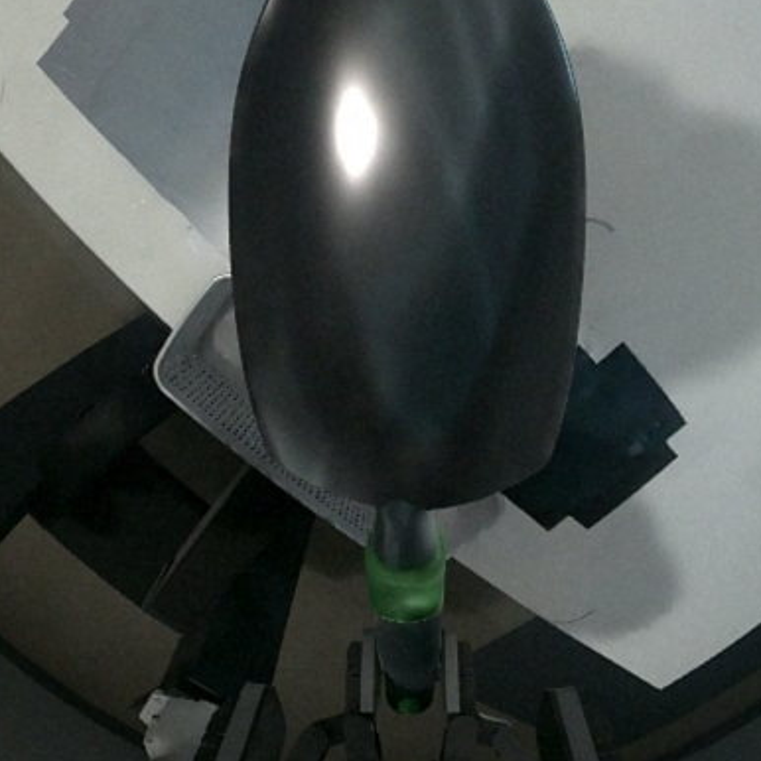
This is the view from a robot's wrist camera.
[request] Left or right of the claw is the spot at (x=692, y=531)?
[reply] right
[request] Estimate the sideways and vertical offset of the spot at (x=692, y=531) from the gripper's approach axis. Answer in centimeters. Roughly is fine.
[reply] right 27, then down 15
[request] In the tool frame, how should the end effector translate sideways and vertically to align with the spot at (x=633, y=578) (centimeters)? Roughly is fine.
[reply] right 22, then down 21
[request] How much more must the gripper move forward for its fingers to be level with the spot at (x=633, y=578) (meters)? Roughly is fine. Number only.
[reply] 0.30
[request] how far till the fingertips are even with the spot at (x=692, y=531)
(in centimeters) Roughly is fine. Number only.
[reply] 29
